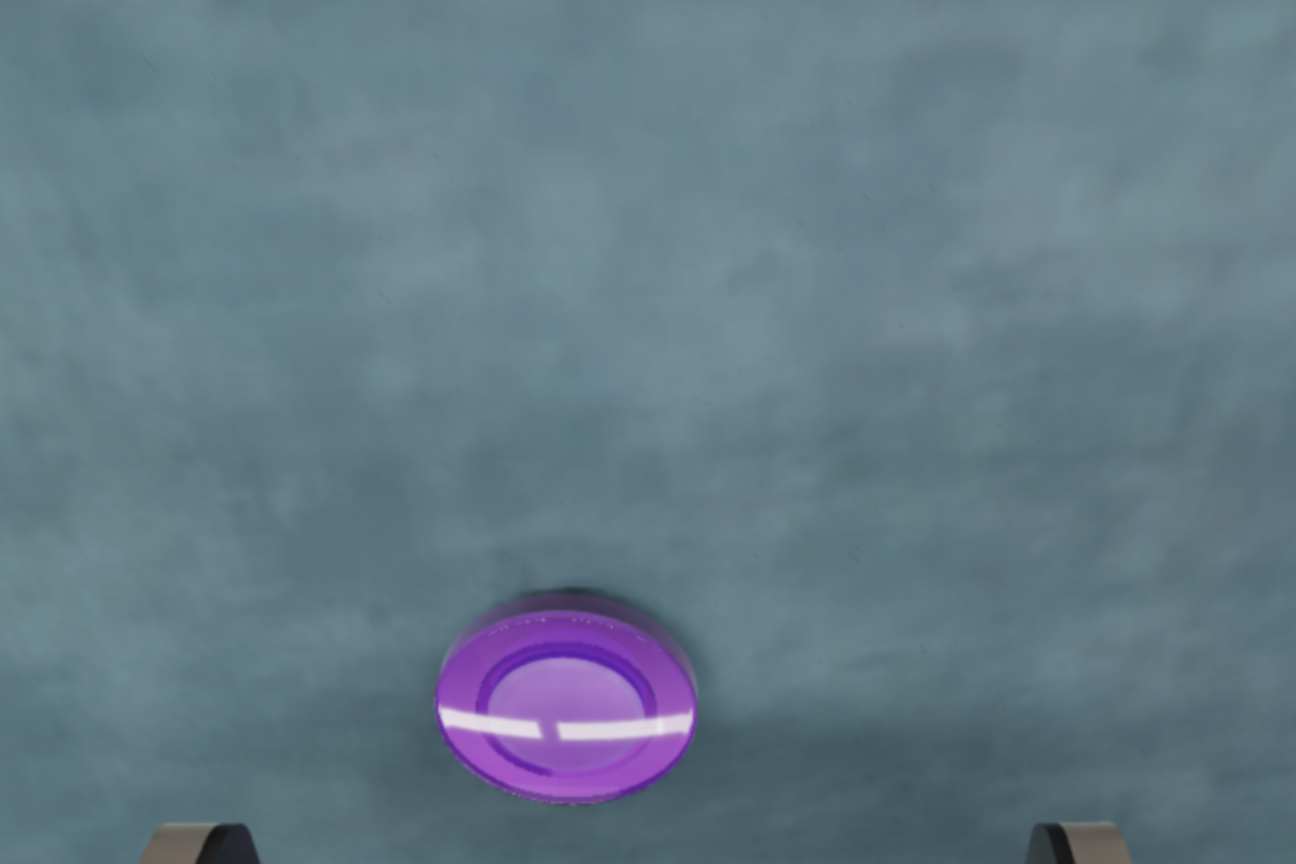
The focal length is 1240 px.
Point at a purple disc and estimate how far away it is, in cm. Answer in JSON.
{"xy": [521, 722], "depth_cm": 14.2}
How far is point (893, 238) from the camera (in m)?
0.116
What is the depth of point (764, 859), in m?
0.168
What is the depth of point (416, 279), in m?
0.117
